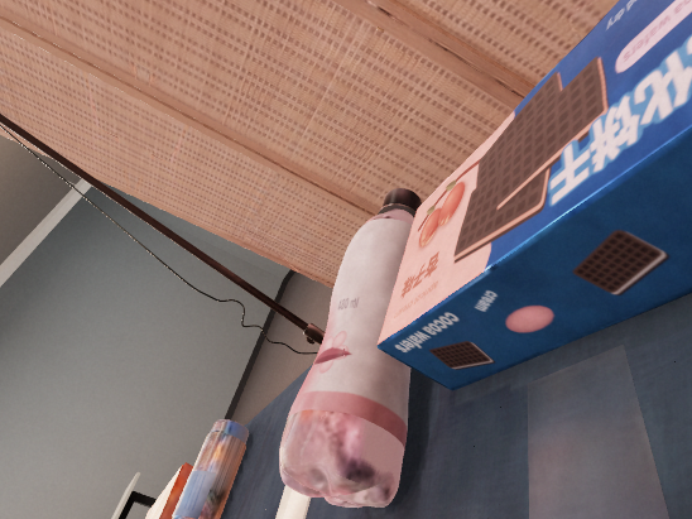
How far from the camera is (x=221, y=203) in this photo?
4.531 feet

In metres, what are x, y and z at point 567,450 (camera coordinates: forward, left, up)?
(0.168, -0.076, -0.064)

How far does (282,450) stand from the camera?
252 millimetres

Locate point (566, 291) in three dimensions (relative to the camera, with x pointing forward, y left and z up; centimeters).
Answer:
(16.8, -7.7, -1.0)

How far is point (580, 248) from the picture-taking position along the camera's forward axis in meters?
0.152

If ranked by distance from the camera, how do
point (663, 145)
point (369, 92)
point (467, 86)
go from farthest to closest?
point (369, 92)
point (467, 86)
point (663, 145)

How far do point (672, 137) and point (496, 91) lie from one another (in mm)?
714

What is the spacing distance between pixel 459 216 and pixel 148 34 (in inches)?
35.71

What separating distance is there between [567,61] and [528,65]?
575 mm

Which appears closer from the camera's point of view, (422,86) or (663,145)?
(663,145)

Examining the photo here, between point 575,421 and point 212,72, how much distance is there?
3.112ft

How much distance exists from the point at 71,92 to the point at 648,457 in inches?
52.27

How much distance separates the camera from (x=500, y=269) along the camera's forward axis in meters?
0.173

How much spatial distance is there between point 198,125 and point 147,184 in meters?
0.404

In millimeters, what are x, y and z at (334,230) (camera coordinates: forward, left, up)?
(1320, 28, 83)

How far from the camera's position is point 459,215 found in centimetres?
22.8

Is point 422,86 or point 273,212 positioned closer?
point 422,86

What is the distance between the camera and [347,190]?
1.139 meters

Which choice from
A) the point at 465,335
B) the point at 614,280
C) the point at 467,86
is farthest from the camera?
the point at 467,86

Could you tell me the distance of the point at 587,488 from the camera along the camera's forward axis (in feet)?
0.507

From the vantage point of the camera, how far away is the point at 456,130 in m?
0.872

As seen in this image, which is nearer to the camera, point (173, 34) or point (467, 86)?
point (467, 86)

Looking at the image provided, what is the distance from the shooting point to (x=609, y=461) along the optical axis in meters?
0.151
